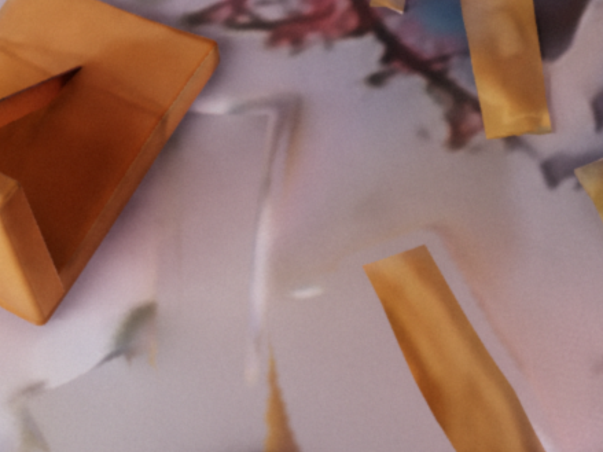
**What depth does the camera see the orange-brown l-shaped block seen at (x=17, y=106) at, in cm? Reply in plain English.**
52.5 cm or so.

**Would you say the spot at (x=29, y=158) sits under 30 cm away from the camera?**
nope

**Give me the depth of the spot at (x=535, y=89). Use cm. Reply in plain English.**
The camera is 55.0 cm from the spot at (x=535, y=89).

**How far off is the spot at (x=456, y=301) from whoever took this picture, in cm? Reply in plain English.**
The camera is 50.8 cm from the spot at (x=456, y=301).

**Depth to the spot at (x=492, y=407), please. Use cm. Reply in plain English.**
That's 48.6 cm.

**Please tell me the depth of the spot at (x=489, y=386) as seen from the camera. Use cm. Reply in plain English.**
It's about 49.0 cm away.

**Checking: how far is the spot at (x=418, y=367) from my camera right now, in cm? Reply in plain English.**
Its depth is about 49.6 cm.

